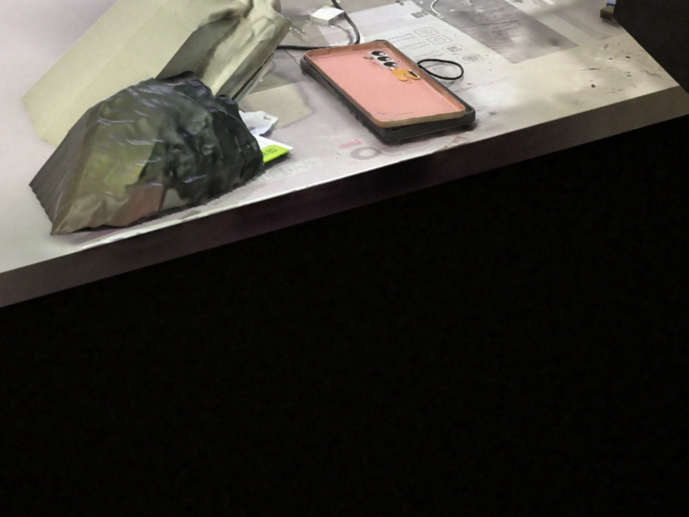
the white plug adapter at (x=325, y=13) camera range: 2.95 m.
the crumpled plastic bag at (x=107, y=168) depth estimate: 2.62 m.
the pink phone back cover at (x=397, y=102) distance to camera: 2.76 m.
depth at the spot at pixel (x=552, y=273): 2.84 m.
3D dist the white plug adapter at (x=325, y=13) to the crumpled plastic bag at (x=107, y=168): 0.39 m.
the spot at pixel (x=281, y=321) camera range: 2.71 m.
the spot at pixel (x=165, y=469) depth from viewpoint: 2.71 m.
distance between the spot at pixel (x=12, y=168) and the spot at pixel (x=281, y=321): 0.25 m.
